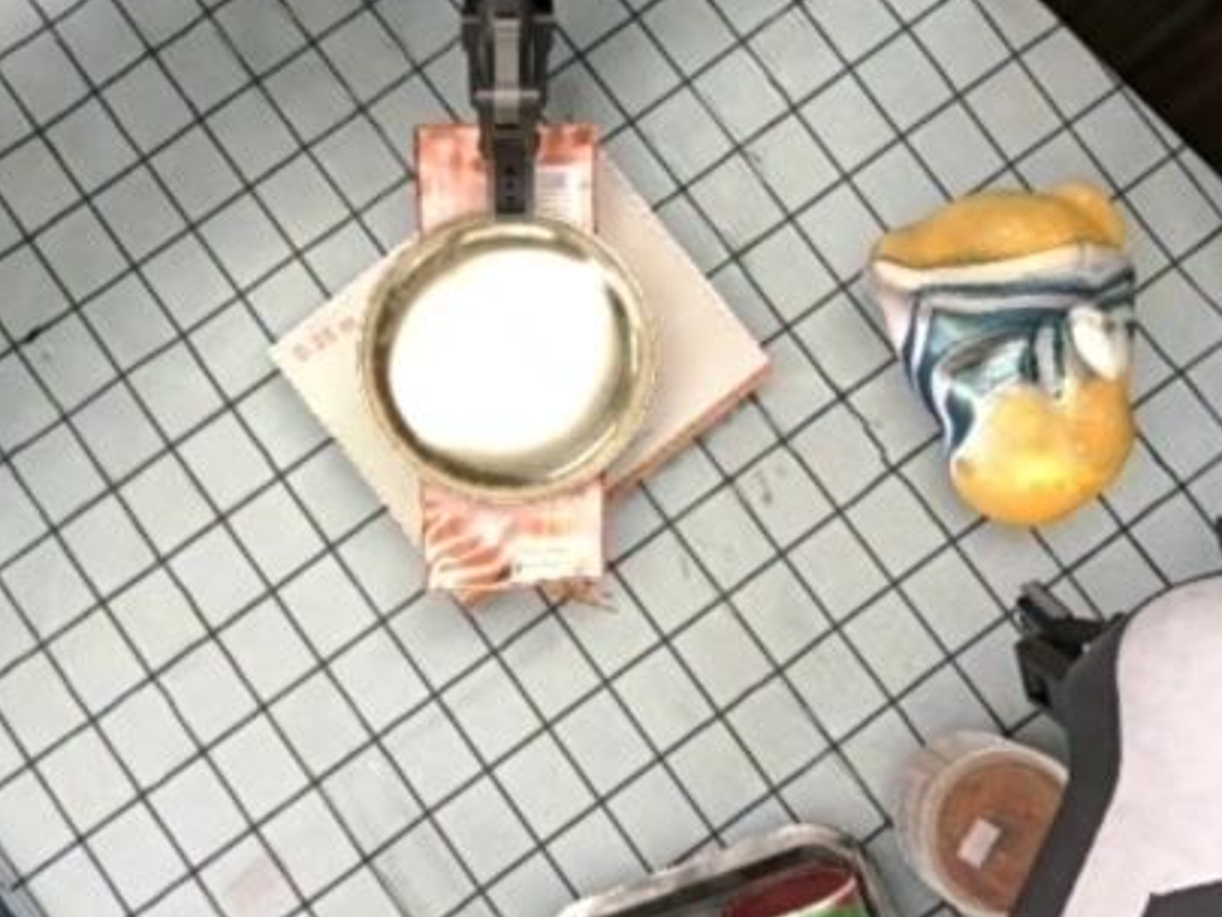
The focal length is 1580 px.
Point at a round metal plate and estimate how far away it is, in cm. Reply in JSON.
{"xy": [478, 378], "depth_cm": 73.7}
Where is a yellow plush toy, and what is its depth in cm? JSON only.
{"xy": [1039, 390], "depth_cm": 74.2}
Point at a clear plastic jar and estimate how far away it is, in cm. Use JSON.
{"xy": [927, 758], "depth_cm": 78.3}
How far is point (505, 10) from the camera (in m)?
0.637
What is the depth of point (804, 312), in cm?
84.3
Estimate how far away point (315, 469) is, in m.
0.835
